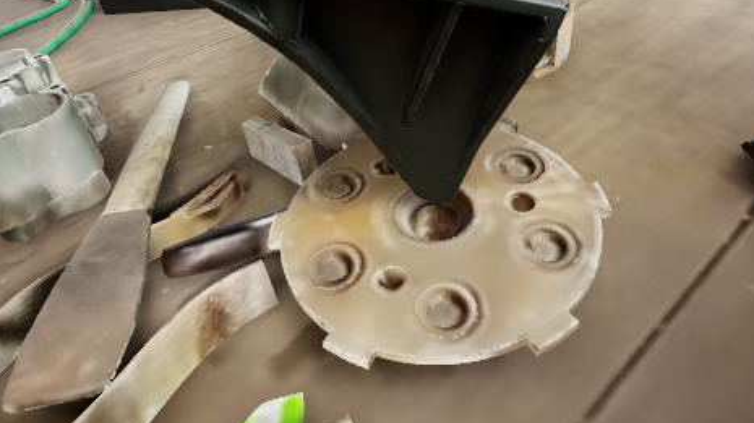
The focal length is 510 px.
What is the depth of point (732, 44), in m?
0.33
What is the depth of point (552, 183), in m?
0.18
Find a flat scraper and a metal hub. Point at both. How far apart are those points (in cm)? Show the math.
Flat scraper: pixel (73, 316), depth ≈ 17.6 cm
Metal hub: pixel (341, 260), depth ≈ 16.7 cm
Difference in the image plane ≈ 9.6 cm
Depth difference = 17.6 − 16.7 = 0.9 cm
Total distance = √(difference in the image plane² + depth difference²) = √(9.6² + 0.9²) = 9.6 cm
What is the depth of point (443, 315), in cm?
14.6
